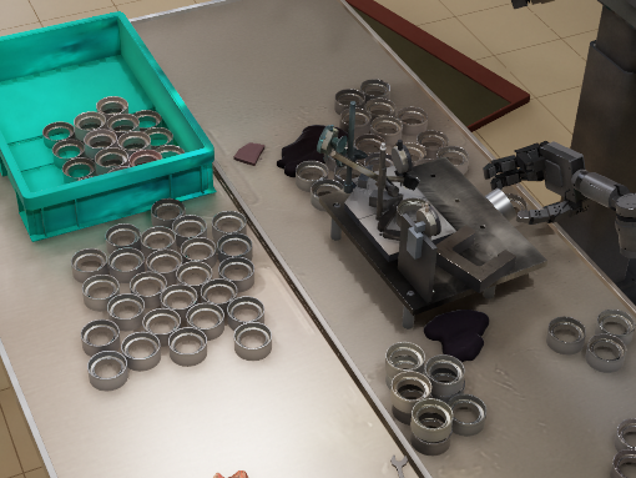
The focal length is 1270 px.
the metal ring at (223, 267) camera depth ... 2.49 m.
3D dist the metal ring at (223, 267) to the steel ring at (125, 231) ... 0.23 m.
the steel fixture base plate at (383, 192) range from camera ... 2.45 m.
